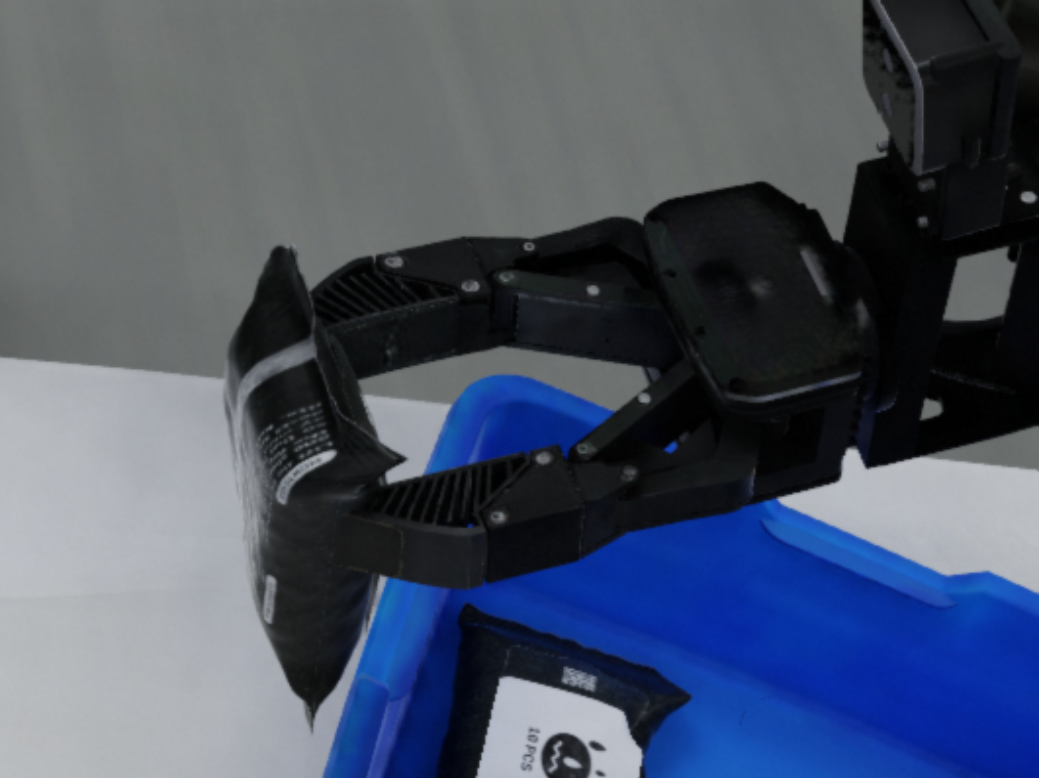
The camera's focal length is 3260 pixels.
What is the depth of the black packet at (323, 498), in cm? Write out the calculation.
Actual span ≈ 12.9 cm
Endpoints: (289, 247), (346, 664)
Apparent span = sqrt((346 - 289)^2 + (664 - 247)^2) = 421 px
Distance from the camera = focal length * actual span / apparent span = 3260 * 12.9 / 421 = 99.9 cm
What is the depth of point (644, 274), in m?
0.98
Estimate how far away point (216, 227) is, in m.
2.39
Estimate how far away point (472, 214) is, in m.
2.49
